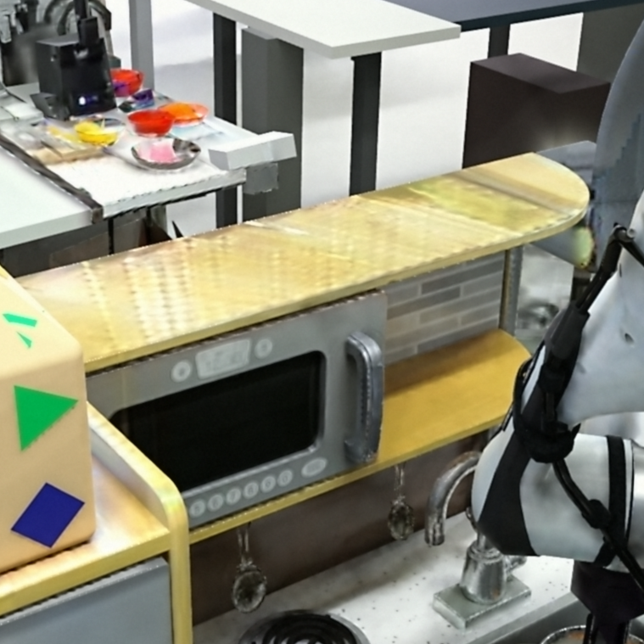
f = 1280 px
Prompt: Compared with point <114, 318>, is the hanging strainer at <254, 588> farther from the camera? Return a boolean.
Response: True

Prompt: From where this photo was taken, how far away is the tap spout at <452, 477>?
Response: The distance between the lens and the tap spout at <452, 477> is 118.8 cm.

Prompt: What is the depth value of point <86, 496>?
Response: The distance from the camera to point <86, 496> comes out to 64.7 cm.

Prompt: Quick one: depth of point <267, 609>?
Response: The depth of point <267, 609> is 129.7 cm.

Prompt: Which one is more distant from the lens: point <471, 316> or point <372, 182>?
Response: Of the pair point <471, 316> and point <372, 182>, the one farther out is point <372, 182>.

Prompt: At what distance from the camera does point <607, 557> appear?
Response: The z-distance from the camera to point <607, 557> is 94.1 cm.

